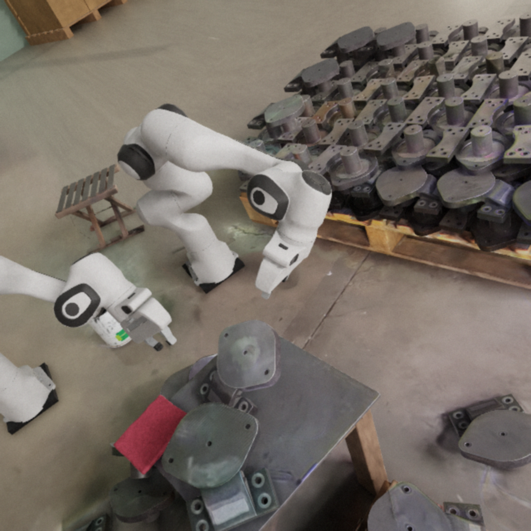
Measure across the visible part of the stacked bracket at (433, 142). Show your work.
True size ≈ 20.5 cm
Endpoints: (391, 151), (466, 136)
Size in the image = √((466 − 391)² + (151 − 136)²) = 76 px
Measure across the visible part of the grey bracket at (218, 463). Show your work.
True size ≈ 20.1 cm
Endpoints: (195, 407), (244, 523)
Size in the image = √((244 − 195)² + (523 − 407)²) = 126 px
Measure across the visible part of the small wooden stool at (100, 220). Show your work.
True size ≈ 32.3 cm
Endpoints: (82, 179), (111, 245)
Size in the image = √((111 − 82)² + (245 − 179)²) = 72 px
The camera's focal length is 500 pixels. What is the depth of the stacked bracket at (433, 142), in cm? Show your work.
Distance from the camera = focal length × true size / size in the image = 500 × 20.5 / 76 = 134.9 cm
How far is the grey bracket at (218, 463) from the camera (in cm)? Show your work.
Distance from the camera = focal length × true size / size in the image = 500 × 20.1 / 126 = 79.8 cm
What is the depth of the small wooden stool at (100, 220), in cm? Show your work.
Distance from the camera = focal length × true size / size in the image = 500 × 32.3 / 72 = 224.3 cm
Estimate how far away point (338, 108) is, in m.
1.77
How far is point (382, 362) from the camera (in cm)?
130.4
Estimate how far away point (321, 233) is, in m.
1.75
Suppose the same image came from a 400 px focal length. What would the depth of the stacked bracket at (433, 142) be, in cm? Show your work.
Distance from the camera = focal length × true size / size in the image = 400 × 20.5 / 76 = 107.9 cm
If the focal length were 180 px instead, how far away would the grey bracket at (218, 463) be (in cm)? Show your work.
Distance from the camera = focal length × true size / size in the image = 180 × 20.1 / 126 = 28.7 cm
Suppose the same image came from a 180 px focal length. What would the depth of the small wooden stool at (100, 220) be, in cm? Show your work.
Distance from the camera = focal length × true size / size in the image = 180 × 32.3 / 72 = 80.7 cm
